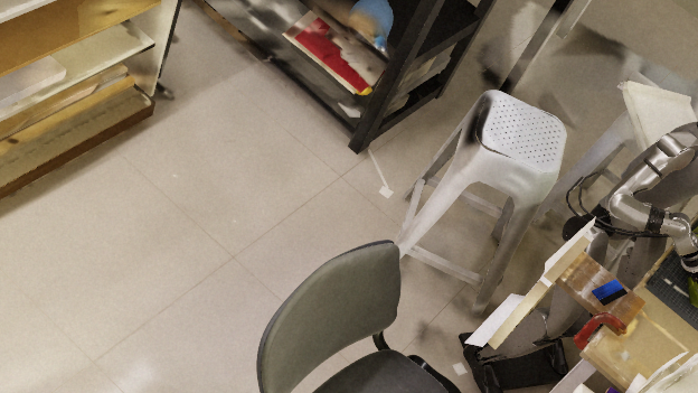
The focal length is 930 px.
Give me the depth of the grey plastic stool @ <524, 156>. 279 centimetres from the camera.
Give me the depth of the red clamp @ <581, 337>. 225 centimetres from the camera.
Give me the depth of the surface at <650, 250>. 269 centimetres from the camera.
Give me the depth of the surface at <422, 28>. 305 centimetres from the camera.
